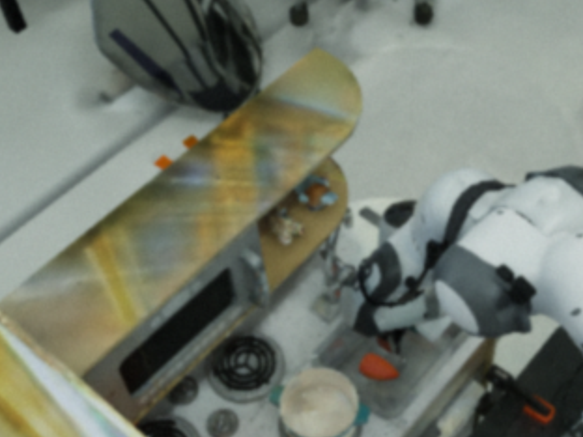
Pixel (466, 19) sits 291 centimeters from the camera.
As the crow flies, pixel (428, 243) to the cream pot at (326, 422) is 53 centimeters.
Pixel (451, 66) lies at a distance from pixel (466, 19) of about 24 centimeters.
